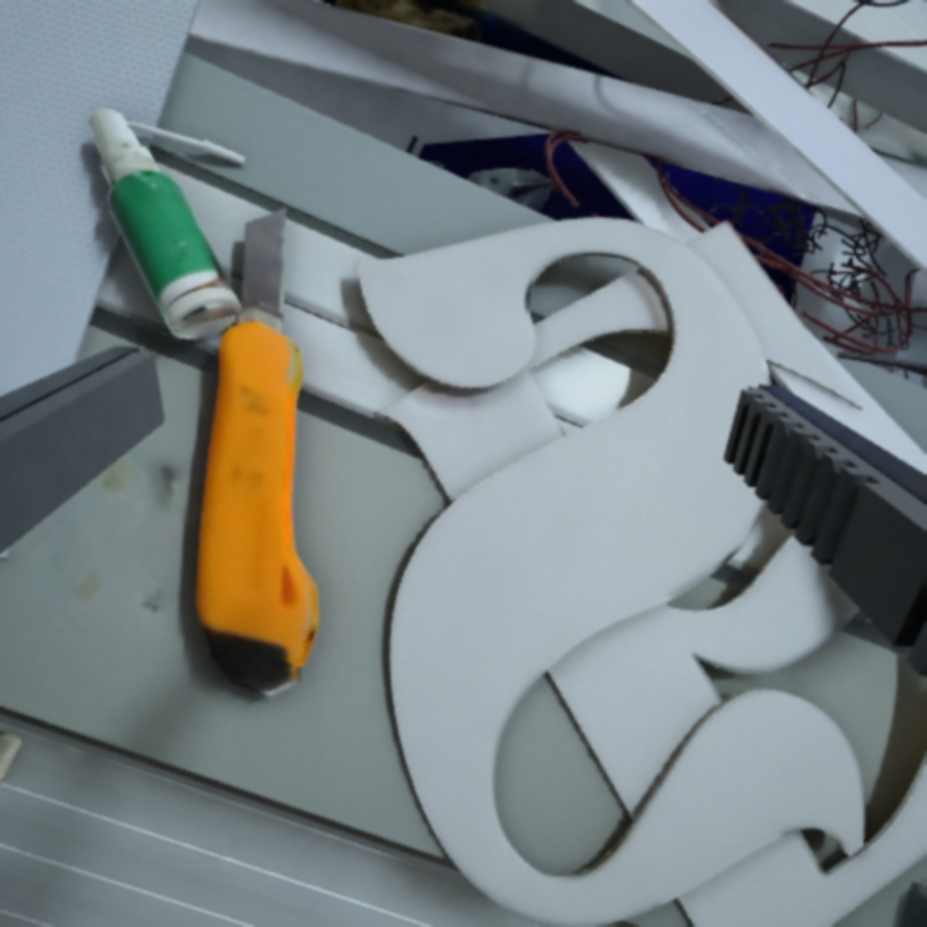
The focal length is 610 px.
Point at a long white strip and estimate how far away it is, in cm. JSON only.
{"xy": [907, 216], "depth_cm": 32.3}
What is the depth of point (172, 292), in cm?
23.8
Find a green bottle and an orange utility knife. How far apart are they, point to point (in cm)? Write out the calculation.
Green bottle: at (200, 299), depth ~ 23.8 cm
Orange utility knife: at (239, 504), depth ~ 23.8 cm
Difference across the image ~ 8.2 cm
Depth difference = 23.8 - 23.8 = 0.0 cm
Total distance = sqrt(difference across the image**2 + depth difference**2) = sqrt(8.2**2 + 0.0**2) = 8.2 cm
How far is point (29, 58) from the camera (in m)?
0.271
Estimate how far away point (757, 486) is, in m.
0.088
